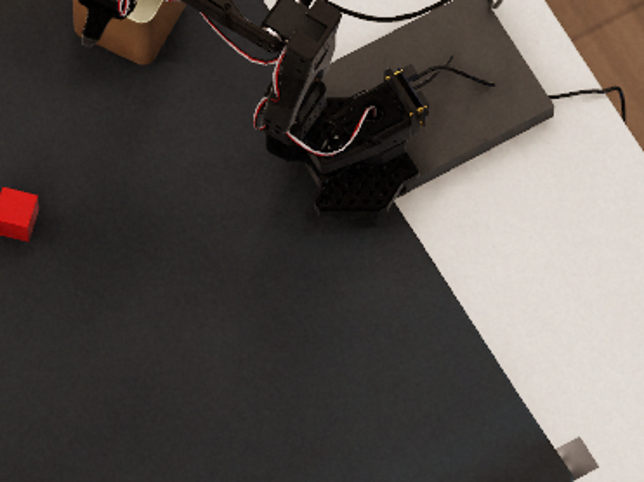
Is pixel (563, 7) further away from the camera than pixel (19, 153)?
Yes.
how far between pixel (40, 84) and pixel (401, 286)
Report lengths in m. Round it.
It comes to 0.3m.
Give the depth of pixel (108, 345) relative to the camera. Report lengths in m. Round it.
Estimated at 4.5m.
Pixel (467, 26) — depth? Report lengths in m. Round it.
It's 4.6m away.
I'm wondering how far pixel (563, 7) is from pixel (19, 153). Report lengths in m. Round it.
Around 1.0m.
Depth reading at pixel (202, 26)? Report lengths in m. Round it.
4.6m from the camera.
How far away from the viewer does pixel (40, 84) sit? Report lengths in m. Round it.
Its depth is about 4.6m.
